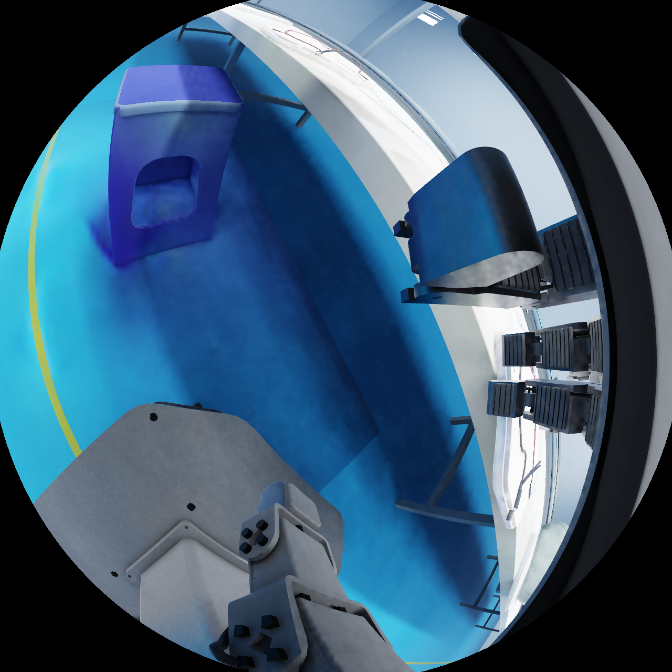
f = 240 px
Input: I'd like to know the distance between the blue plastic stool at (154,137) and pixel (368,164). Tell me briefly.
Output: Somewhere around 500 millimeters.
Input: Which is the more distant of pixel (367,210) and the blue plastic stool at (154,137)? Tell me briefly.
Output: Pixel (367,210) is the more distant one.
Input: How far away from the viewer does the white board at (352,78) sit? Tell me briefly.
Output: Roughly 198 millimeters.
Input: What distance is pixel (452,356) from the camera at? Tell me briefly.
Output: 186 millimeters, roughly.
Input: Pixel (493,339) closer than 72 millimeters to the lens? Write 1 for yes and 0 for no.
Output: 0
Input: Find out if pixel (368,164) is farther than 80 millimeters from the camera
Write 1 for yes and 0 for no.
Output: 1
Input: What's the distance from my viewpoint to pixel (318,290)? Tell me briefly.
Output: Looks like 1014 millimeters.
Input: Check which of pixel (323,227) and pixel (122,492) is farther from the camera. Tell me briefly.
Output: The farther one is pixel (323,227).
